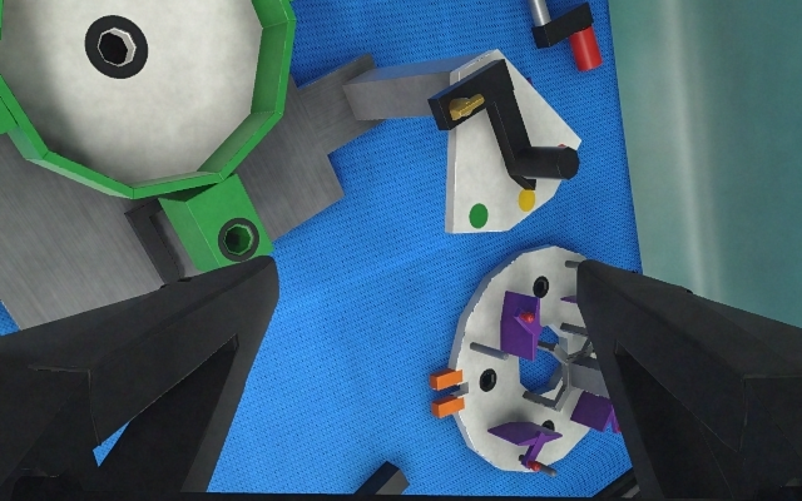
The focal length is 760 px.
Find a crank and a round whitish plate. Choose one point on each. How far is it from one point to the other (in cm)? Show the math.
Crank: at (585, 40), depth ~ 48.5 cm
Round whitish plate: at (504, 407), depth ~ 48.7 cm
Offset across the image ~ 24.0 cm
Depth offset = 48.7 - 48.5 = 0.2 cm
Total distance = sqrt(offset across the image**2 + depth offset**2) = sqrt(24.0**2 + 0.2**2) = 24.0 cm
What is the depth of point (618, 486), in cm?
57.3
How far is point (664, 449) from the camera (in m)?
0.129
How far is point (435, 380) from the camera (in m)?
0.453
